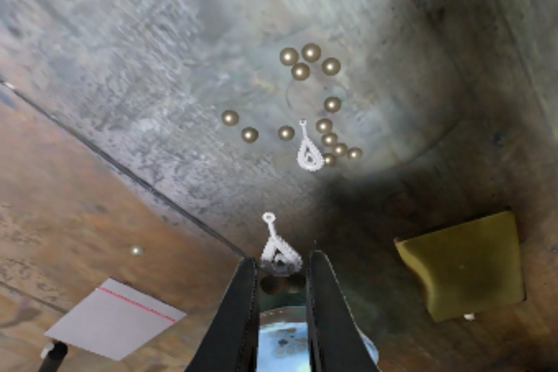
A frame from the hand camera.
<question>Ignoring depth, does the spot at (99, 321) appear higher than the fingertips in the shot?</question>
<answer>no</answer>
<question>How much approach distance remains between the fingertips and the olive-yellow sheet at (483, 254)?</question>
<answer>roughly 6.1 cm</answer>
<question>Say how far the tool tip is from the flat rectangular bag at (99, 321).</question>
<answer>roughly 17.8 cm</answer>
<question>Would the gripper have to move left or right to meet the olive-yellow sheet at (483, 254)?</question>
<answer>right</answer>
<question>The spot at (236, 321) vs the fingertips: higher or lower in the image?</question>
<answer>lower</answer>
